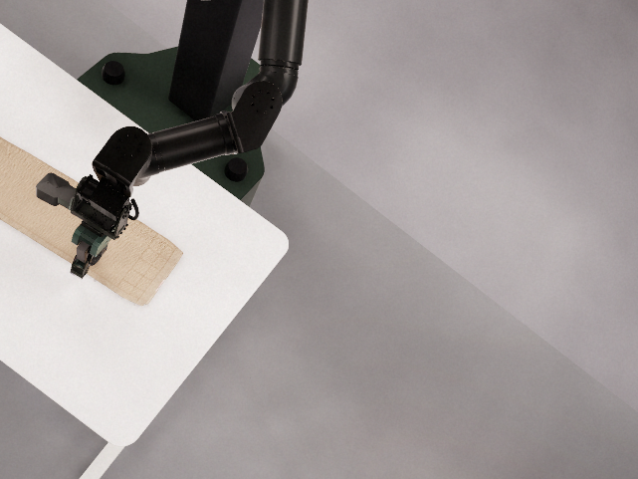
**Question:** How far into the scene is pixel [187, 216], counting from the camera? I need it in metres. No need to be exact.
**Answer:** 1.8

**Question:** How much more distant from the viewpoint is pixel [335, 242] than pixel [241, 186]? I need it in metres. No need to be exact.
**Answer:** 0.4

**Question:** Pixel [187, 216] to pixel [241, 186], how far? I need it in metres. No need to be exact.
**Answer:** 0.6

**Question:** Would pixel [29, 163] be farther from the viewpoint than pixel [284, 148]? Reply YES or NO.
**Answer:** NO

**Question:** I'm wondering how far pixel [29, 163] is from pixel [363, 447]. I need it in metres. No need to be exact.
**Answer:** 1.3

**Question:** camera to pixel [363, 447] distance pls
I need it in metres. No need to be exact.
**Answer:** 2.5

